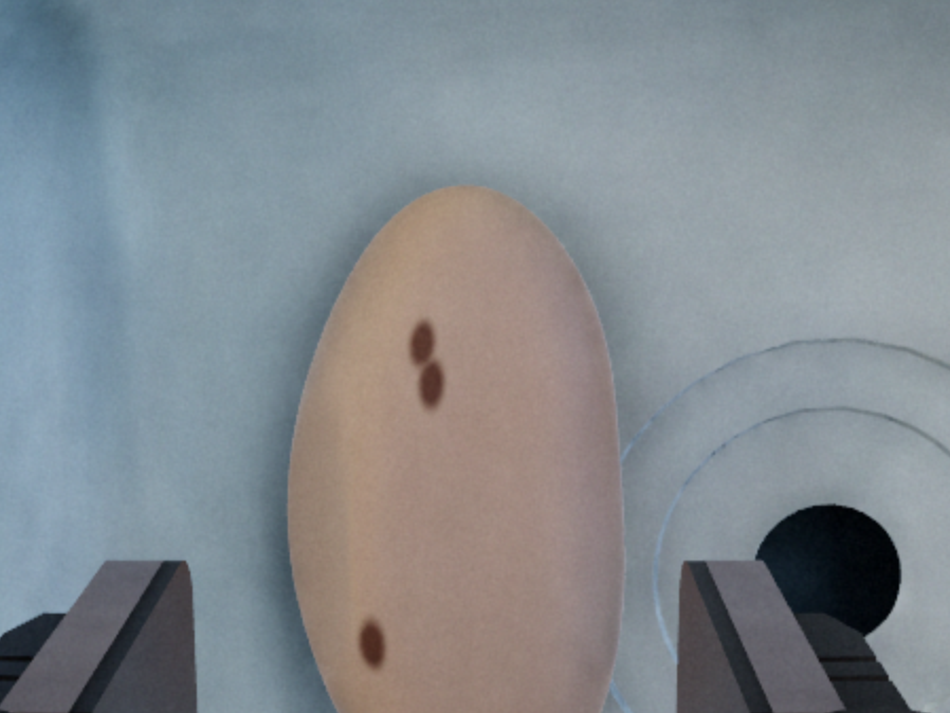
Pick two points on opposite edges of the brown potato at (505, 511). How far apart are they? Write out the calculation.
True size ≈ 3.6 cm
Edge pixels: (287, 521), (623, 506)
Size in pixels = √((623 − 287)² + (521 − 506)²) = 336 px
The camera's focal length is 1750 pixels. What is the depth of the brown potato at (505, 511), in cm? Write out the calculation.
Depth = focal length × true size ÷ size in pixels = 1750 × 3.6 ÷ 336 = 18.8 cm
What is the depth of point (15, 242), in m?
0.196
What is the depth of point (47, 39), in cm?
19.5
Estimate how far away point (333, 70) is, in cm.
19.8
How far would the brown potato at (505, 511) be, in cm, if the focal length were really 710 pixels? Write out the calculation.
Depth = focal length × true size ÷ size in pixels = 710 × 3.6 ÷ 336 = 7.6 cm
